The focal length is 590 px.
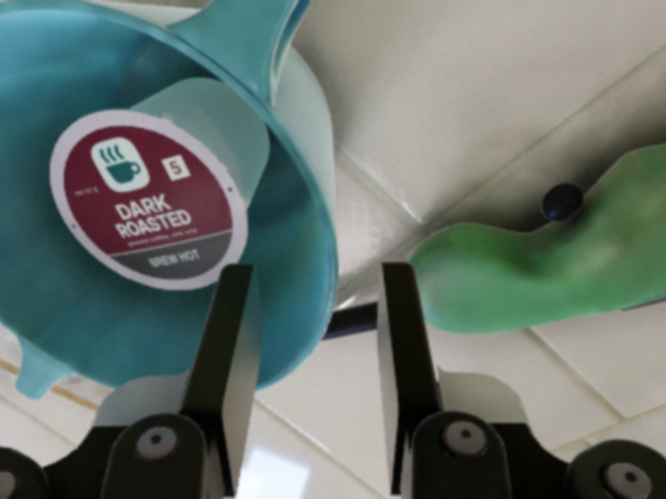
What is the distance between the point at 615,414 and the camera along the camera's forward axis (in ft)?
0.690

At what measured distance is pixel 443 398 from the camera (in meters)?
0.087

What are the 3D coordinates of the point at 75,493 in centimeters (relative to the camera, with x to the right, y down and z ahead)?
(-3.3, 3.1, 7.5)

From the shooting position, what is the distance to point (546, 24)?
14.4cm

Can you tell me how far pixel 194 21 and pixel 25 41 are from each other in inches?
2.05

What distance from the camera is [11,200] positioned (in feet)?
0.501

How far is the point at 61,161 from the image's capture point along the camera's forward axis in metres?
0.138

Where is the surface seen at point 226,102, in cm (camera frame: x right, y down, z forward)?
(-2.8, -3.8, 15.4)

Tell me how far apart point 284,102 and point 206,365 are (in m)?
0.053

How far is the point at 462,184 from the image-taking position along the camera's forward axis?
17.3 cm

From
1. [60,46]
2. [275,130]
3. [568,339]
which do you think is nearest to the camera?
[275,130]

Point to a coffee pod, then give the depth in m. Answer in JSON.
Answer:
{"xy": [139, 200], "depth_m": 0.138}

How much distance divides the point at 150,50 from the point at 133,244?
57 millimetres

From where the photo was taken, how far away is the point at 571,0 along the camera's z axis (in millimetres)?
140

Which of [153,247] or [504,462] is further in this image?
[153,247]

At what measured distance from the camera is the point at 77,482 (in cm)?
7.6

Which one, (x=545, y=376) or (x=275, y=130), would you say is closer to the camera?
(x=275, y=130)

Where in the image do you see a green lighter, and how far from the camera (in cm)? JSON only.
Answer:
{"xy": [468, 276], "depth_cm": 16.7}

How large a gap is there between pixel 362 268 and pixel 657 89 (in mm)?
99
